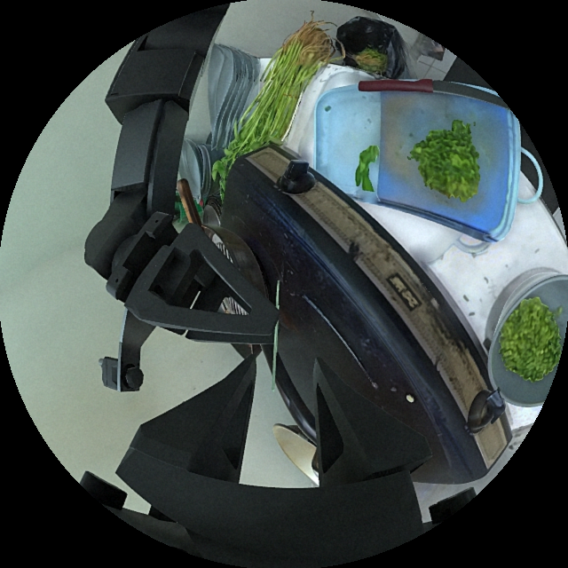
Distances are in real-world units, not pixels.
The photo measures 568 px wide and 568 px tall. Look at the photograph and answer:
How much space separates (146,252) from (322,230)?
187 millimetres

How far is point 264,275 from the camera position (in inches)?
12.82

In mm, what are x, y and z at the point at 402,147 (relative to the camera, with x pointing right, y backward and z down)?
(141, -166, -162)

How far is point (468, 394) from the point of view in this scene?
0.13m

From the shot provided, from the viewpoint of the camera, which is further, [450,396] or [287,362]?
[287,362]

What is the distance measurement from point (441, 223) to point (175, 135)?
1.056 feet

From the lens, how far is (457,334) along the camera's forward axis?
16.3cm

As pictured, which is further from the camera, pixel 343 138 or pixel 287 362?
pixel 287 362

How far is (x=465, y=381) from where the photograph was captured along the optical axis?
0.464ft

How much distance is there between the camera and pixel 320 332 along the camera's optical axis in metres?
0.27

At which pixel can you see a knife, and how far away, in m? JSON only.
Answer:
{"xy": [380, 85], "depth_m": 0.132}

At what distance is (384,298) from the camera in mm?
190

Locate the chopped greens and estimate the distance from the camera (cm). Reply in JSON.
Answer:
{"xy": [500, 337], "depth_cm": 12.7}

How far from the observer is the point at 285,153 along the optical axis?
301 mm

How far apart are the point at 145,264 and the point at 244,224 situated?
9.58 inches

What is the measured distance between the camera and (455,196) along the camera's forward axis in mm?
140

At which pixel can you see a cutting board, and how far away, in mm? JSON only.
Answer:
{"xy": [400, 181], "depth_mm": 187}

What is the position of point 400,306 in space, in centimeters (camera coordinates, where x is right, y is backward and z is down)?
(12.5, -18.5, 2.4)

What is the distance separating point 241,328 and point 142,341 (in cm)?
10.5

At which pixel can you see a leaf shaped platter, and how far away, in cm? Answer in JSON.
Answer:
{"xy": [224, 68], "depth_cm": 27.4}
